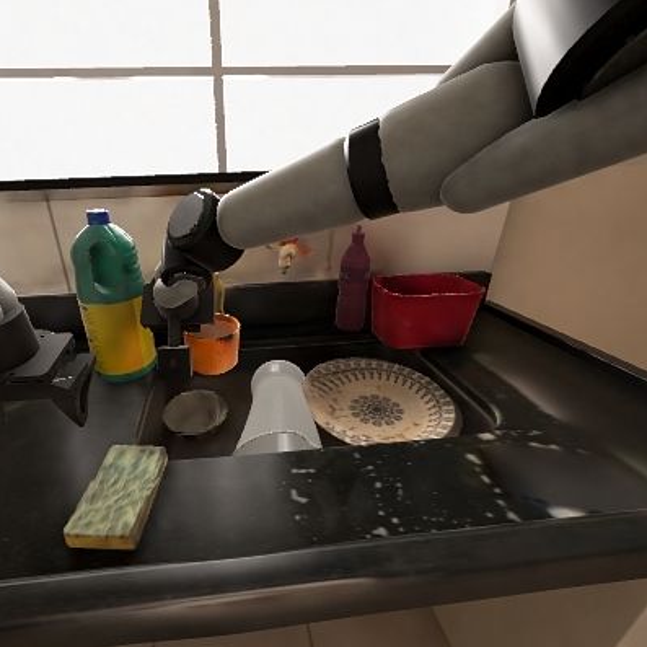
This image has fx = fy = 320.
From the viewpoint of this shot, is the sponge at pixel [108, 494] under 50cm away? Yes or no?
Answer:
Yes
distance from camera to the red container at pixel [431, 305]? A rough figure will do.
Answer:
67cm
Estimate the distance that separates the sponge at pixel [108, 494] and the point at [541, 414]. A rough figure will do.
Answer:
59cm
